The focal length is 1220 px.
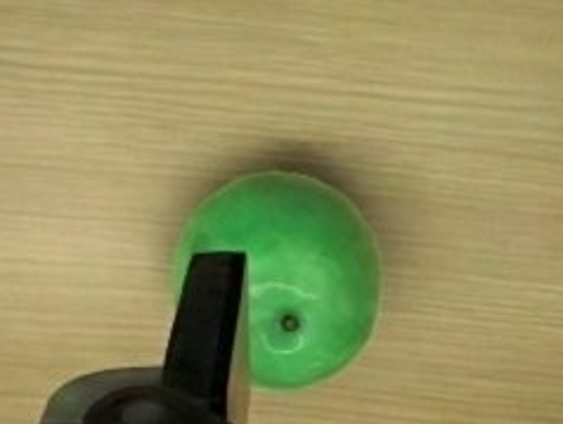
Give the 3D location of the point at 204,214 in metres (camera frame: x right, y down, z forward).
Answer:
(-0.028, 0.001, 0.443)

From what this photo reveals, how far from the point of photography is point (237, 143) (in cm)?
48.0

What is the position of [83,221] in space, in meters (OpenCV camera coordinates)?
(-0.078, 0.004, 0.484)

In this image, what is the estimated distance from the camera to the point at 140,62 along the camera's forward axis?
47.1 cm

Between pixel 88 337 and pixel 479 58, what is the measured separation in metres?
0.192

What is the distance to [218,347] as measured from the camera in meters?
0.132

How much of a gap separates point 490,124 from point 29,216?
18.6 centimetres

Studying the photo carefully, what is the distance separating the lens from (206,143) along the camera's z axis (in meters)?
0.479

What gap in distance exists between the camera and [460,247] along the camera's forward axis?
19.49 inches

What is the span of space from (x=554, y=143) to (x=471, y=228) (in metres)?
0.048

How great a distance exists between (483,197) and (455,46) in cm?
6.3

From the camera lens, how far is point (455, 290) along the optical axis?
19.64 inches

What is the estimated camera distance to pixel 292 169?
1.587 ft

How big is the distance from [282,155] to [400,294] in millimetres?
76

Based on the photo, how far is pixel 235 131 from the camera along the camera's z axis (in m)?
0.479

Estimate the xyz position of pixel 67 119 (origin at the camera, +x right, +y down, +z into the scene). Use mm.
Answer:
(-83, -36, 474)

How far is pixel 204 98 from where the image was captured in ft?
1.559

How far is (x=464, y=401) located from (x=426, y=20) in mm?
159
